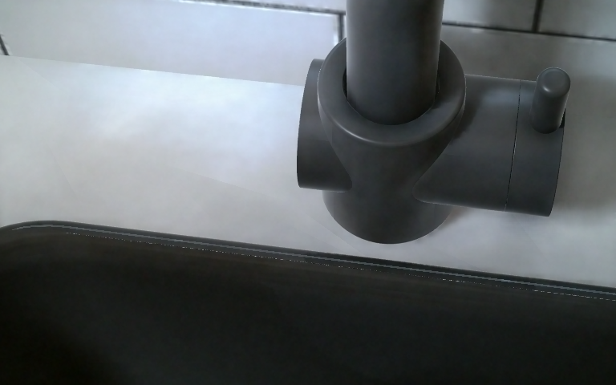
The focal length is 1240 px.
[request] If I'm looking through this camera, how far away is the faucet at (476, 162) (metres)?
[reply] Roughly 0.290 meters
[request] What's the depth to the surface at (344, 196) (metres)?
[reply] Roughly 0.309 meters
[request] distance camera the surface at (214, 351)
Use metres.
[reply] Roughly 0.341 meters
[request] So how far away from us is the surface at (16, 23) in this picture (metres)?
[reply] Roughly 0.344 meters
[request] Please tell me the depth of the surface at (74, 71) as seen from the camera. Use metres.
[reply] Roughly 0.355 meters
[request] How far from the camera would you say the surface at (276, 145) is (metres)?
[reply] Roughly 0.339 meters
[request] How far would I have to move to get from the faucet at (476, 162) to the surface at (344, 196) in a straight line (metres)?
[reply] Roughly 0.036 meters
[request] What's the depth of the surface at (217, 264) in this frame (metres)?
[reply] Roughly 0.316 meters
